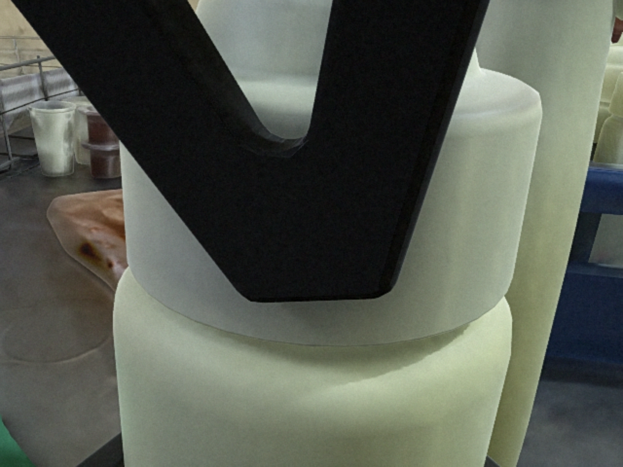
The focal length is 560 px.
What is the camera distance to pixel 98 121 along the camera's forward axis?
536 mm

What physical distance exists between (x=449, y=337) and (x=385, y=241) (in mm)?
26

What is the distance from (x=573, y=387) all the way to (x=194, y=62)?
0.313 m

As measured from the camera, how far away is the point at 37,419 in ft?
0.831

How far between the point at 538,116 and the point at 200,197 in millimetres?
39

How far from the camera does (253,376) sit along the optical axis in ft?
0.198

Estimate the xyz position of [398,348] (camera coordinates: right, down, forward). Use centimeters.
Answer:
(1.0, 1.3, 6.3)

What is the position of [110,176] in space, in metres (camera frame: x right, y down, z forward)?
(-0.199, -0.057, 0.560)

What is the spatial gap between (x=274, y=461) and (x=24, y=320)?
30.9 cm

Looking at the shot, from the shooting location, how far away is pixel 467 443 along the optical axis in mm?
70

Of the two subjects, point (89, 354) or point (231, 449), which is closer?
point (231, 449)

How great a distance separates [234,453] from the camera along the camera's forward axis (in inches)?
2.46

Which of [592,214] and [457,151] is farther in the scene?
[592,214]

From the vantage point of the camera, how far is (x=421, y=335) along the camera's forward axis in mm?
60

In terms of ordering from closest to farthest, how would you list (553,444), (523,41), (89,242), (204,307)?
(204,307)
(523,41)
(553,444)
(89,242)

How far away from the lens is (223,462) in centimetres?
6.3

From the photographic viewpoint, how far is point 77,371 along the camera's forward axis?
28.6 centimetres
